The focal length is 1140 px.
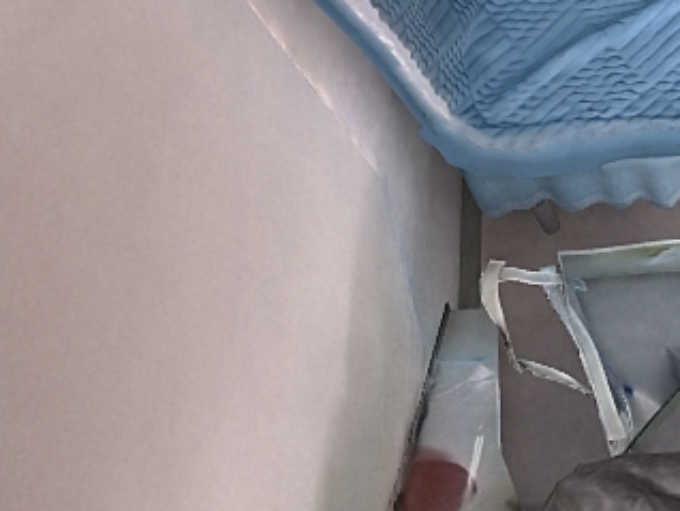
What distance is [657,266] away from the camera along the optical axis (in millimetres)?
1134

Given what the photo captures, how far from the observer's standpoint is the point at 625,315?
1166 millimetres

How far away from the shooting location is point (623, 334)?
3.805 ft

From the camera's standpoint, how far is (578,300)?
119.1 centimetres

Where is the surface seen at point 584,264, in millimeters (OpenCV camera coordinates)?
(241, 8, 1111)

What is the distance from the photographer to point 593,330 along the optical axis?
1.172m

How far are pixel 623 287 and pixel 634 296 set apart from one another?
0.015 meters

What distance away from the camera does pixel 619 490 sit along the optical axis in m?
0.750

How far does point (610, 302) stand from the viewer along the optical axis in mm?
1176

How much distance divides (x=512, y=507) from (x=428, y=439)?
124 millimetres

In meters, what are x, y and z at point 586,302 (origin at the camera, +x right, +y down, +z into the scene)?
(0.259, 0.049, 1.186)

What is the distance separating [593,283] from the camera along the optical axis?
1.190 meters

